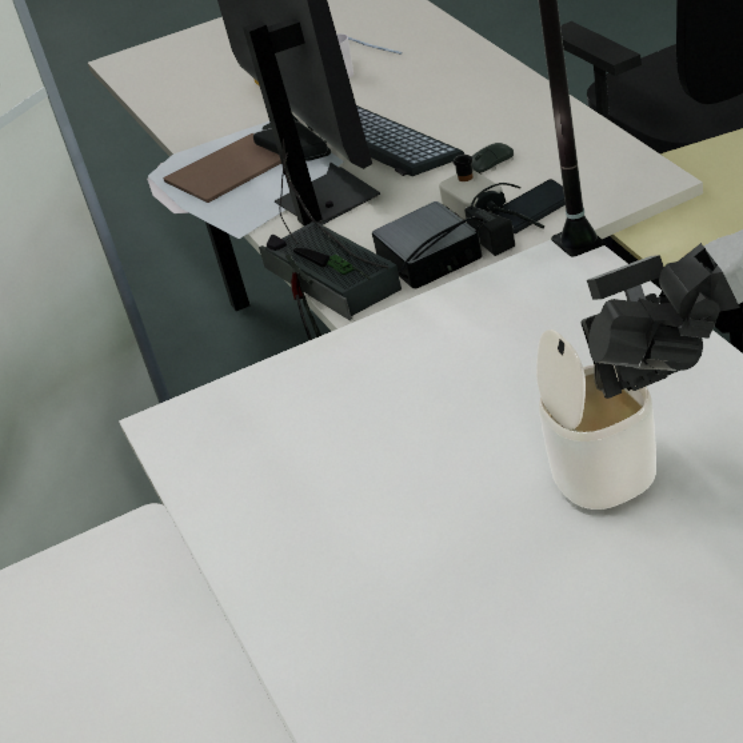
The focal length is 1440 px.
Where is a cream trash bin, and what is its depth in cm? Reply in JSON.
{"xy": [619, 448], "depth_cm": 176.5}
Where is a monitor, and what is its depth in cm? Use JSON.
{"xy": [304, 79], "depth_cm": 250.5}
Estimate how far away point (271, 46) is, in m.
2.38
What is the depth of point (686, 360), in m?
1.63
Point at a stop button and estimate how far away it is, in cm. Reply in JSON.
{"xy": [455, 199], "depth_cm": 252.3}
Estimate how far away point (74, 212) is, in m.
2.50
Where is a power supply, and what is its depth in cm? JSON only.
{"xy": [354, 291], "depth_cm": 231.1}
